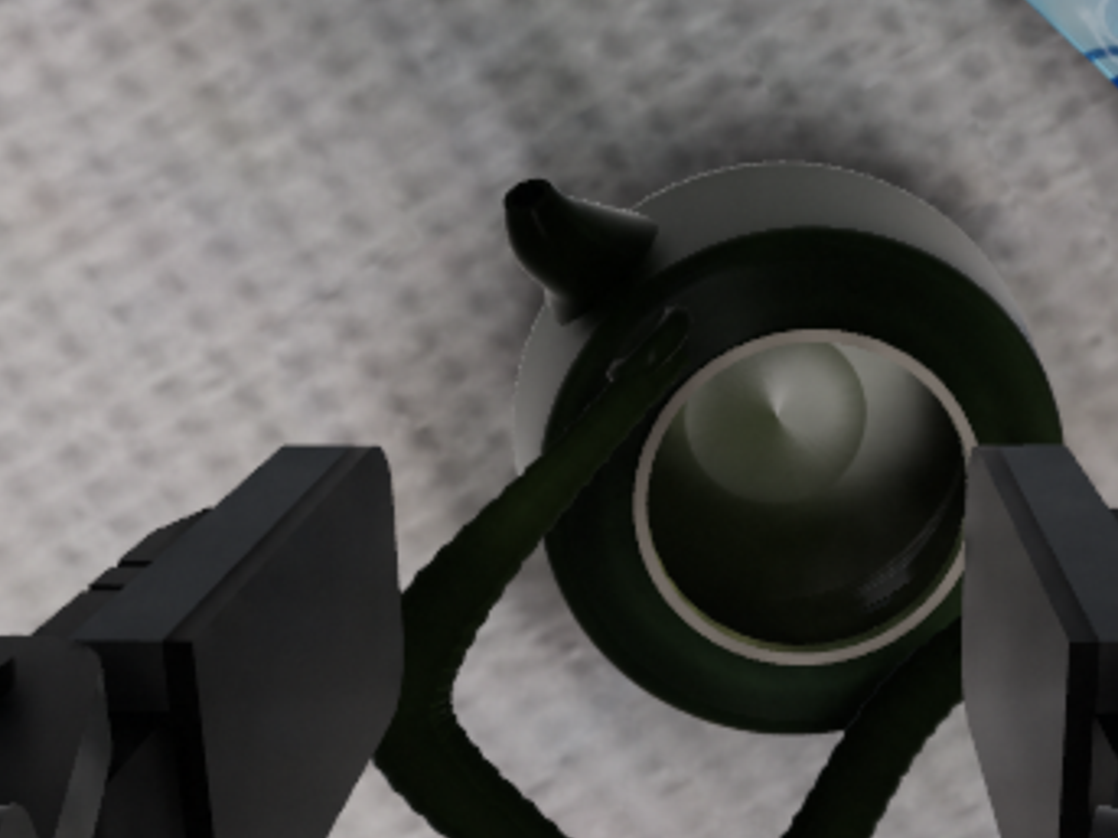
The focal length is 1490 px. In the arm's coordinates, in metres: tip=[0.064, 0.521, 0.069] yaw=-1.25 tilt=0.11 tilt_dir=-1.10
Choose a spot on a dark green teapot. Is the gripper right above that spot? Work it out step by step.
Dark green teapot: at (842, 392)
Going straight down, the gripper lands at: (641, 283)
Offset right in the picture ≈ 0.040 m
Offset up in the picture ≈ -0.030 m
Picture right, in the arm's axes = (cos(yaw), sin(yaw)) = (cos(-1.25), sin(-1.25)) = (0.315, -0.949)
Picture up, in the arm's axes = (-sin(yaw), cos(yaw)) = (0.949, 0.315)
Move = offset right × picture right + offset up × picture up = 0.040 × (0.315, -0.949) + (-0.030) × (0.949, 0.315) = (-0.016, -0.047) m
Goal = tip + move = (0.064, 0.521) + (-0.016, -0.047) = (0.048, 0.474) m
Length of the move = √((-0.016)² + (-0.047)²) = 0.050 m
Lined up (within 0.02 m)? 0.050 ≥ 0.02, so no
